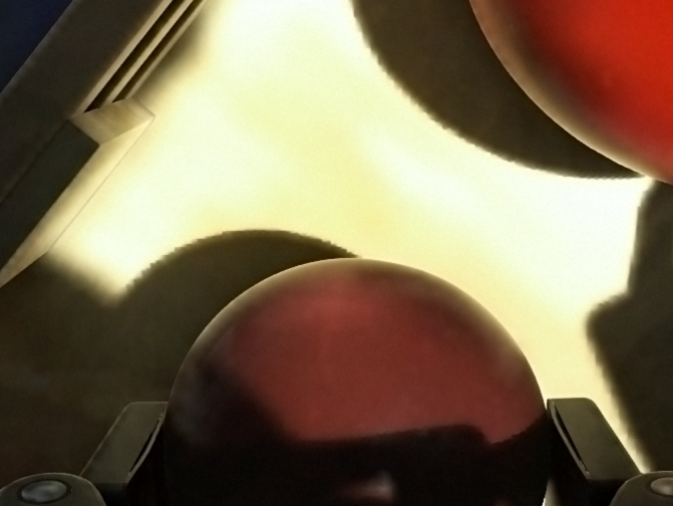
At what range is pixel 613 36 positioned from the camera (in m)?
0.14

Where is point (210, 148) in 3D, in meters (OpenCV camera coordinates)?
(-0.022, -0.018, 0.209)

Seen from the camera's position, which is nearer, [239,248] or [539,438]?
[539,438]

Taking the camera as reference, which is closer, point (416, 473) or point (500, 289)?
point (416, 473)

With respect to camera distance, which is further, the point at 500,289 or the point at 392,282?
the point at 500,289

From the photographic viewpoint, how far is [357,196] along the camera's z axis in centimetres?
21.0

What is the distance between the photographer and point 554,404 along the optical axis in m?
0.17

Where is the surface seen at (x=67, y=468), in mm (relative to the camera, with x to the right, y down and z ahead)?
(-48, 39, 220)

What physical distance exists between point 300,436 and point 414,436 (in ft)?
0.04

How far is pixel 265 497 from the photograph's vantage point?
0.15m

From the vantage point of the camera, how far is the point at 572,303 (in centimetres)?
21.3

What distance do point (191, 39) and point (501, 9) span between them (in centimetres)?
6.8

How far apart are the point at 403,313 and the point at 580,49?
39mm

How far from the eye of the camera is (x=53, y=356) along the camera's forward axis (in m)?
0.22

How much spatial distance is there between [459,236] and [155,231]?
0.174 feet

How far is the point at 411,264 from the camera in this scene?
21.2 cm

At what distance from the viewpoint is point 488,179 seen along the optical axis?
0.21 m

